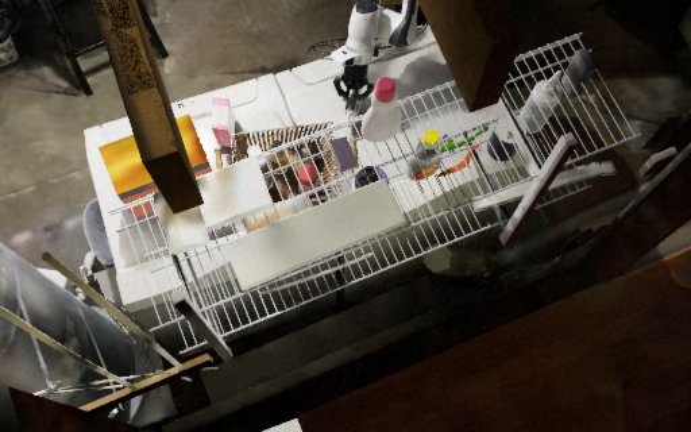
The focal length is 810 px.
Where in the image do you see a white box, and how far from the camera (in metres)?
(243, 186), 1.834 metres

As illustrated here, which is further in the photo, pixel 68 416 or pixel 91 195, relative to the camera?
pixel 91 195

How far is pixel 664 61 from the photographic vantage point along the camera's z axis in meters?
3.796

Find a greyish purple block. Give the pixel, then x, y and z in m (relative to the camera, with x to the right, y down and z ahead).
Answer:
[347,155], at (0.005, -0.139, 1.867)

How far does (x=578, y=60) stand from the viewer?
193.6 cm

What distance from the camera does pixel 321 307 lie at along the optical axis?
10.929ft

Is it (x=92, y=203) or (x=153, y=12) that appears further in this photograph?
(x=153, y=12)

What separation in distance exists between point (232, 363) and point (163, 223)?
1.589 meters

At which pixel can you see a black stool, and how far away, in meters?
(51, 15), 3.246 meters

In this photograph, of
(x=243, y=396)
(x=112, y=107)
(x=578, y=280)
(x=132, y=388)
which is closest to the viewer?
(x=132, y=388)

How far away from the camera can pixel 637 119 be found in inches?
145.46

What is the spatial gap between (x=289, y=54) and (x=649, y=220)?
1870 mm

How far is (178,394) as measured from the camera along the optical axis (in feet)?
10.813

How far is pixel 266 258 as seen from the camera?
1.803 metres

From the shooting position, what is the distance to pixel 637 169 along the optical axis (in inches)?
142.49

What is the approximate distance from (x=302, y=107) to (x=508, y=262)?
49.00 inches

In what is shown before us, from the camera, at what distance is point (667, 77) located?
376.9 cm

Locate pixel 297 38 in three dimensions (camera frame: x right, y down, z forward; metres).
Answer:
(-0.228, -0.843, 3.833)

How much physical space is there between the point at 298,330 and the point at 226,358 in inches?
45.22

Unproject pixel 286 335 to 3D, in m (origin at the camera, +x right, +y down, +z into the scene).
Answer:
(-0.243, 0.494, 3.337)
